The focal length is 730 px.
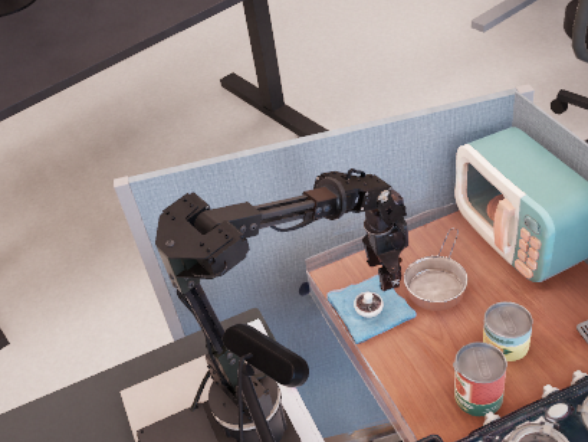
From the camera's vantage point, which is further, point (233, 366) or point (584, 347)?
point (584, 347)

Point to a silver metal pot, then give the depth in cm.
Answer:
(427, 285), 119.5 cm

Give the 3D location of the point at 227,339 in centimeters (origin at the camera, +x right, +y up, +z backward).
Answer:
(-6.4, -11.4, -70.8)

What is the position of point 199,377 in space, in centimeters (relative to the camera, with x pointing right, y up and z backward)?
(-14.5, -23.9, -111.7)

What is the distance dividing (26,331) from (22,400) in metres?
0.252

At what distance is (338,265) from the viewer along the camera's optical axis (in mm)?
1254

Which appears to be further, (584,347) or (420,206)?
(420,206)

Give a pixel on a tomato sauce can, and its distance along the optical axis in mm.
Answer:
(483,383), 963 mm

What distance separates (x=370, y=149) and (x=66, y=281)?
143.2cm

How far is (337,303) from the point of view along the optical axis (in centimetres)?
118.2

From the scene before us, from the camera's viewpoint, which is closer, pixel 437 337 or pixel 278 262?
pixel 437 337

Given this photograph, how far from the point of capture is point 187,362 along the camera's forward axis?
1.153m

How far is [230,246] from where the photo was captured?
28.92 inches

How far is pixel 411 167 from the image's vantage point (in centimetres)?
127.5

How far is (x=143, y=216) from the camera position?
4.032 feet

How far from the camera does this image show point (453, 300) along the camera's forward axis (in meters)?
1.143

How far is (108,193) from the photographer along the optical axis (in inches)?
103.65

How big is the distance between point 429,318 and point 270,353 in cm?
52.2

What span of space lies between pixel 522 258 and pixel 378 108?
1.703 metres
